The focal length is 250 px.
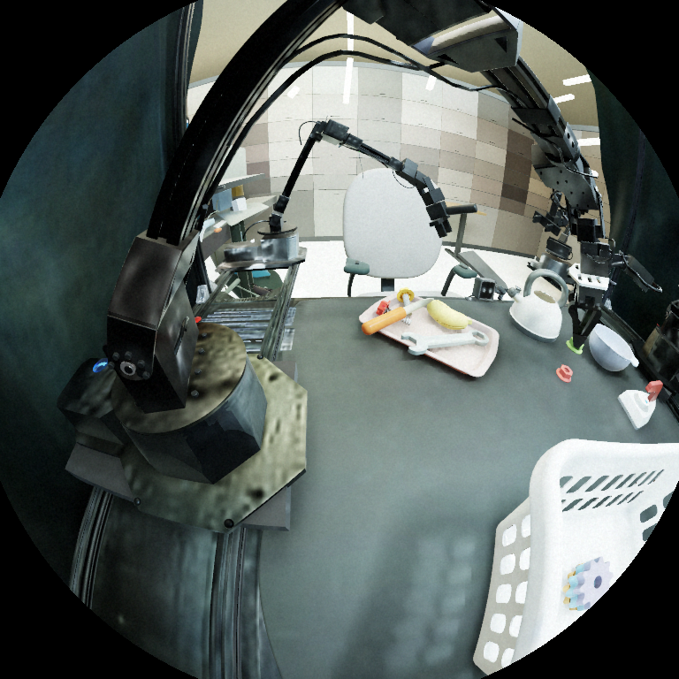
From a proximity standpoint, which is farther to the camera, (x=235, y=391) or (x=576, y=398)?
(x=576, y=398)

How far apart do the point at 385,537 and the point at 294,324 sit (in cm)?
33.5

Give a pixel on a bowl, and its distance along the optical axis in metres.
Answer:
(611, 360), 0.280 metres

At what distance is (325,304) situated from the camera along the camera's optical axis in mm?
471

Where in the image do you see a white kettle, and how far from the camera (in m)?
(533, 308), 0.379 m

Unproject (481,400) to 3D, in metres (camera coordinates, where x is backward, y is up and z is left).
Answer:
(-0.285, -0.079, -0.183)

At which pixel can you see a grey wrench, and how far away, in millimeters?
(430, 342), 350 millimeters

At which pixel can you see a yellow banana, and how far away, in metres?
(461,322), 0.379 metres

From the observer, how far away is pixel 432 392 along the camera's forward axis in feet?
0.988

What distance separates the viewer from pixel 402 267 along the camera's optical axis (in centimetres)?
107.7

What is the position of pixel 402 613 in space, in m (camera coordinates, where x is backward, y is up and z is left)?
(-0.109, -0.214, -0.049)

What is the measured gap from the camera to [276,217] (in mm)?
522

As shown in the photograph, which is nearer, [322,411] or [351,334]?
[322,411]

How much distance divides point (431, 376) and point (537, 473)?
21.9cm

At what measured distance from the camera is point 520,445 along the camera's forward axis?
0.227m

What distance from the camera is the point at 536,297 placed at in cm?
38.3

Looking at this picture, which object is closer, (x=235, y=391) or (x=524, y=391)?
(x=235, y=391)

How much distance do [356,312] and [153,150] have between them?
45.0 centimetres

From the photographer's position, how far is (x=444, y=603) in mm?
111

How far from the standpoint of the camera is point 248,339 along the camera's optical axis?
15.19 inches

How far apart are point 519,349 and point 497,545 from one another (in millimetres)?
334
